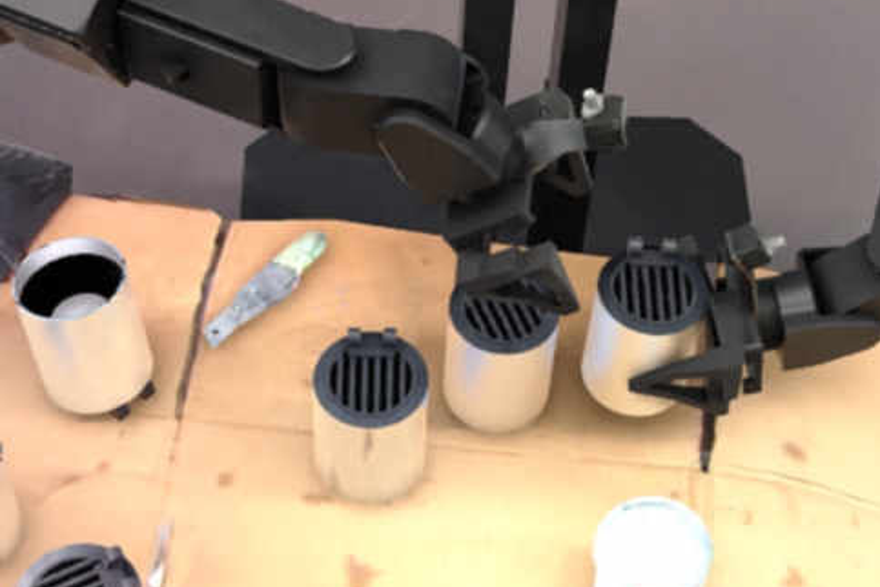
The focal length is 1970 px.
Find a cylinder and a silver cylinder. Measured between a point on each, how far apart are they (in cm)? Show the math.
Cylinder: pixel (368, 389), depth ≈ 142.0 cm
Silver cylinder: pixel (640, 321), depth ≈ 144.6 cm
Offset across the image ≈ 20.2 cm
Depth offset = 144.6 - 142.0 = 2.6 cm
Distance = sqrt(offset across the image^2 + depth offset^2) = sqrt(20.2^2 + 2.6^2) = 20.4 cm
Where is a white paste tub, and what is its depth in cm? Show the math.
Pixel: (669, 535)
Edges: (593, 554), (712, 554)
Apparent size = 712 - 593 = 119 px
True size ≈ 8.5 cm
Depth = focal length * true size / apparent size = 1970 * 8.5 / 119 = 140.7 cm
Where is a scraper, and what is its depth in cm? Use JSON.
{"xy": [286, 265], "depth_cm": 160.0}
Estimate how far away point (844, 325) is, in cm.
148.4
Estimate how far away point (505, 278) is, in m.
1.25
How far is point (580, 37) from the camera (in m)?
1.84
